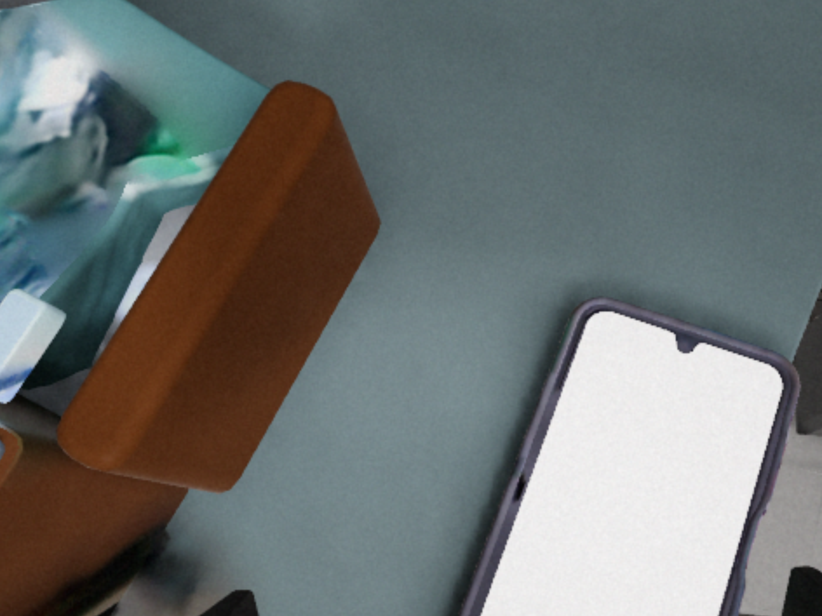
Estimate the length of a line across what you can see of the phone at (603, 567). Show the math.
Actual size ≈ 7.9 cm
Endpoints: (489, 530), (739, 611)
Apparent size = √((739 − 489)² + (611 − 530)²) = 263 px
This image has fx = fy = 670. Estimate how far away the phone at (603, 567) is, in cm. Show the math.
Distance = focal length × actual size ÷ apparent size = 670 × 7.9 ÷ 263 = 20.1 cm
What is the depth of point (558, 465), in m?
0.22
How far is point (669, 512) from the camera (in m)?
0.21
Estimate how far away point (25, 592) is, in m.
0.18
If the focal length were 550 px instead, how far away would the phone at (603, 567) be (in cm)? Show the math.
Distance = focal length × actual size ÷ apparent size = 550 × 7.9 ÷ 263 = 16.5 cm
